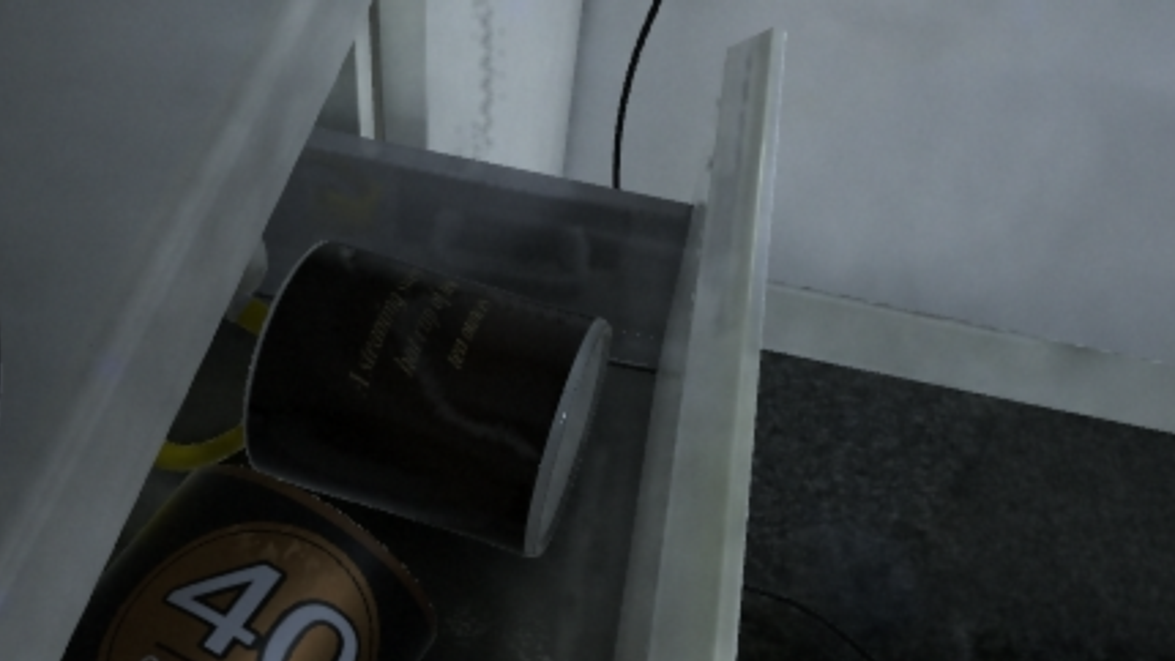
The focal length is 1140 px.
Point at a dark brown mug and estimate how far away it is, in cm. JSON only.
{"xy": [400, 359], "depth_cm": 36.4}
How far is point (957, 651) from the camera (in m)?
1.245
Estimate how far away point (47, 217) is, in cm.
22.5
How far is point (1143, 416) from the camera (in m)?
1.465
